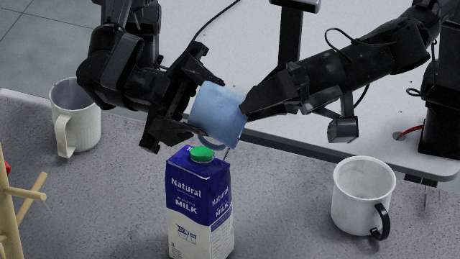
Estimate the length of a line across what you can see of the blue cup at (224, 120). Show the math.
Real size: about 7.0 cm
Endpoints: (191, 107), (243, 128)
Size in pixels = sqrt((243 - 191)^2 + (128 - 107)^2) = 56 px
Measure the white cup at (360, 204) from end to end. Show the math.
Real size: about 12.2 cm
Endpoints: (357, 235), (367, 156)
Size in pixels = sqrt((367 - 357)^2 + (235 - 156)^2) = 80 px
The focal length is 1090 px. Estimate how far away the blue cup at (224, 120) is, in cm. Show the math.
Distance from the camera = focal length * real size / size in pixels = 1090 * 7.0 / 56 = 136.2 cm
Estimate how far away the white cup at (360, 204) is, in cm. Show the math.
Distance from the camera = focal length * real size / size in pixels = 1090 * 12.2 / 80 = 166.2 cm
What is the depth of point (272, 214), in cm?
171.0
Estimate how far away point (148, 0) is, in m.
1.734
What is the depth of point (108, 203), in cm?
171.9
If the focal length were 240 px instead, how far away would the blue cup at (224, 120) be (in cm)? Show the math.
Distance from the camera = focal length * real size / size in pixels = 240 * 7.0 / 56 = 30.0 cm
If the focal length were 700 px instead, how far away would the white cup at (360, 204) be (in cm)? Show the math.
Distance from the camera = focal length * real size / size in pixels = 700 * 12.2 / 80 = 106.8 cm
